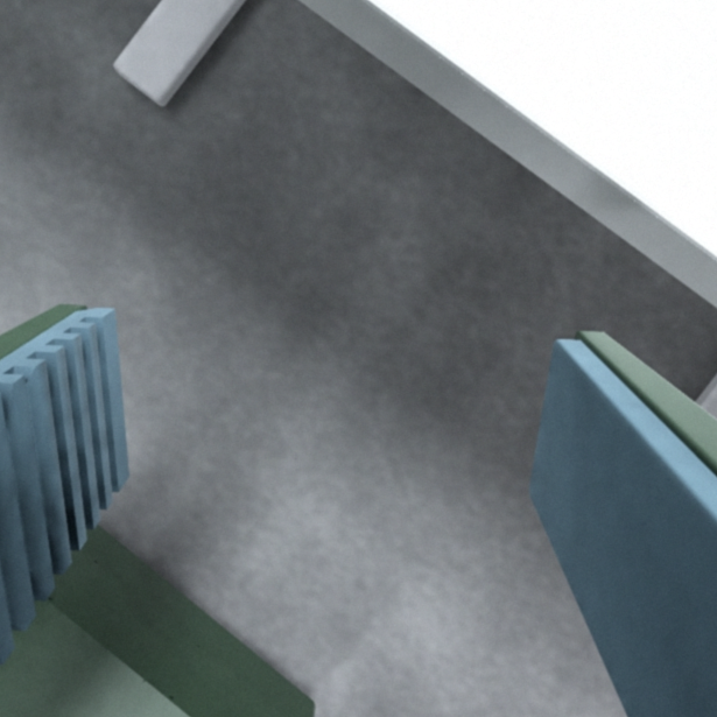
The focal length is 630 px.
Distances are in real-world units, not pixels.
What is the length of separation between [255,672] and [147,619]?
0.159 m

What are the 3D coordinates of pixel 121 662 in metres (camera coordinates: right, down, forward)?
(-0.234, 0.301, 0.618)

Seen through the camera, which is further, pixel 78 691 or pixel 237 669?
pixel 237 669

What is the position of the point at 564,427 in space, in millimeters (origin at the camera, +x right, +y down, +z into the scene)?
(24, 8, 73)

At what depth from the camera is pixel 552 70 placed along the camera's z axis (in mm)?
145

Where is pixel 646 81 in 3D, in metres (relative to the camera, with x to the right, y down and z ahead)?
(0.067, -0.064, 0.145)

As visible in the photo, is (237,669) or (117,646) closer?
(117,646)

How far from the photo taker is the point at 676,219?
0.145m

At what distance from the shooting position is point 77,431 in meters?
0.070

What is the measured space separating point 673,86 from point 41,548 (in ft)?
0.512

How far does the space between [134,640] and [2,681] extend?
12.5cm

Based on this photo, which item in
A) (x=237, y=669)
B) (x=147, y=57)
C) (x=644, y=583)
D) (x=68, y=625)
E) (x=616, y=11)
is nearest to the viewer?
(x=644, y=583)

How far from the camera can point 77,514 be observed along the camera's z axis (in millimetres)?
70

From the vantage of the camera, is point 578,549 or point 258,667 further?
point 258,667

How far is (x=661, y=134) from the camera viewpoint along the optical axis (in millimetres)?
145

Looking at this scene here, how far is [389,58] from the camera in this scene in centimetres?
16.3

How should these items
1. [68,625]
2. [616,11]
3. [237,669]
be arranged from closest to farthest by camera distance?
[616,11] < [68,625] < [237,669]

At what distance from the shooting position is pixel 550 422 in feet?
0.255

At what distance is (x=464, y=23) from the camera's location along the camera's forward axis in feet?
0.473

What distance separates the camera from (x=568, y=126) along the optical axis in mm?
145

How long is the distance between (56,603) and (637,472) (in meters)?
0.696
